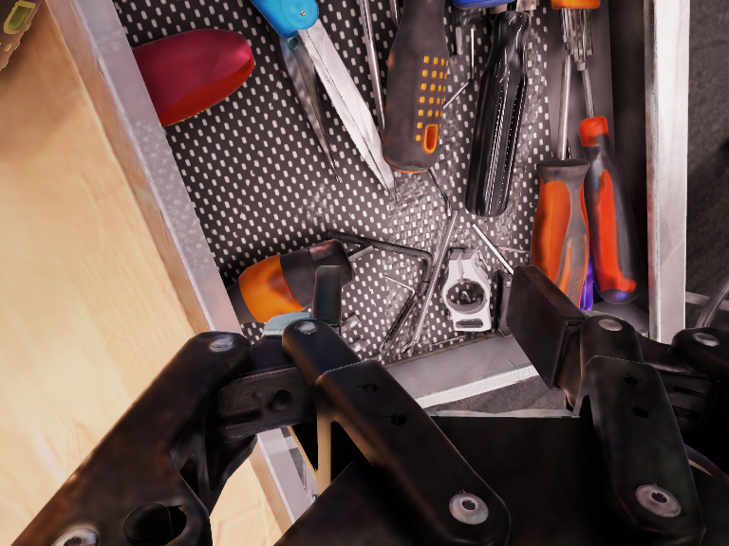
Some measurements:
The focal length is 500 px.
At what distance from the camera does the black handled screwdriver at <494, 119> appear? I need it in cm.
around 26.7 centimetres
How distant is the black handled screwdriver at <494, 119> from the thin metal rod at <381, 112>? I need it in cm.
around 6.0 centimetres
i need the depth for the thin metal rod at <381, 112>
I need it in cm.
around 27.1 centimetres
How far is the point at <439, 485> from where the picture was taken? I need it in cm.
around 6.8 centimetres
